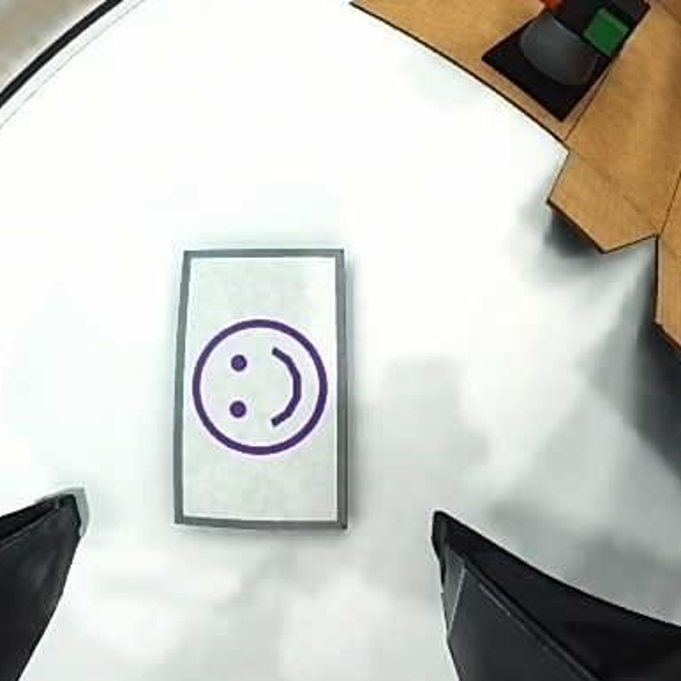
Operator: How far should the jaws open to grab the whiteboard?
Robot: 2.4 inches
Operator: I'd like to know which is nearer the camera: the whiteboard or the box at x=644, y=124.
Robot: the whiteboard
